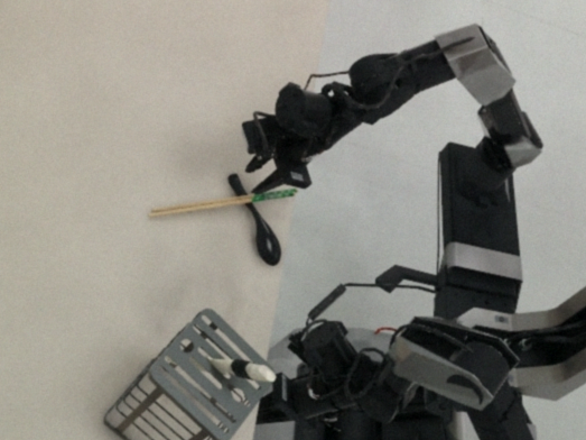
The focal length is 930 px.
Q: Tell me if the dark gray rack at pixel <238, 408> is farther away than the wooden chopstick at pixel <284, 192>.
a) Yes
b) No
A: b
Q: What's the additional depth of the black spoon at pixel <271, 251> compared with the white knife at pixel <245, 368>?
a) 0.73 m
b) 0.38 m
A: b
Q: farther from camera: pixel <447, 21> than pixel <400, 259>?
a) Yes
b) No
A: a
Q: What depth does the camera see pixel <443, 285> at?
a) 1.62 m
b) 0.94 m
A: a
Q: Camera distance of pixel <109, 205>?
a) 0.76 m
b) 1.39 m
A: b
